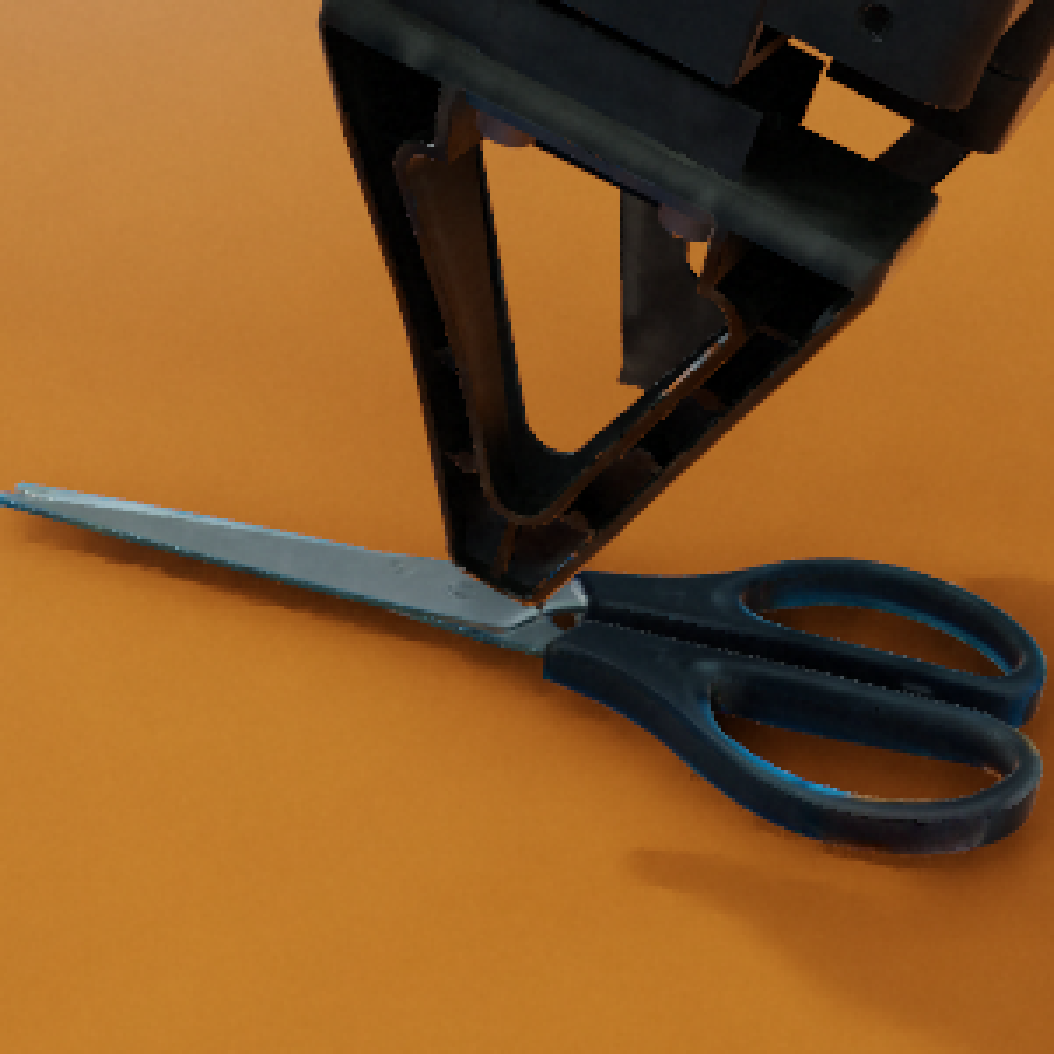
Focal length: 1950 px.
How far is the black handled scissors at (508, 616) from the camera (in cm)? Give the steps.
Actual span: about 16.4 cm
Opposite edges: (4, 490), (1035, 748)
Span in the image = sqrt((1035 - 4)^2 + (748 - 490)^2) = 1063 px
Distance = focal length * actual span / span in the image = 1950 * 16.4 / 1063 = 30.1 cm
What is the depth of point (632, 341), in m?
0.287
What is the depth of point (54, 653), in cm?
28.6
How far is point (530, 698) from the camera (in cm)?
28.9
